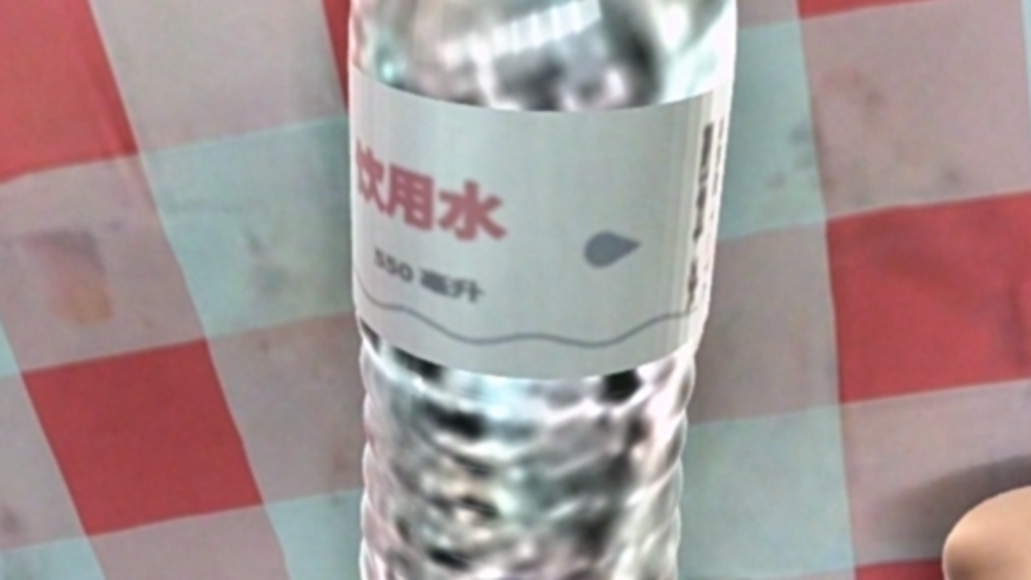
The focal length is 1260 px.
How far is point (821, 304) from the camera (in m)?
0.24
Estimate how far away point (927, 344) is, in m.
0.24
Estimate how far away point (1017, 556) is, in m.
0.22
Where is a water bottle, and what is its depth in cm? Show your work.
Location: (509, 325)
Opposite edges: (354, 299), (709, 299)
Size in the image = 709 - 354 = 355 px
Actual size: about 5.4 cm
Distance from the camera = focal length * actual size / size in the image = 1260 * 5.4 / 355 = 19.2 cm
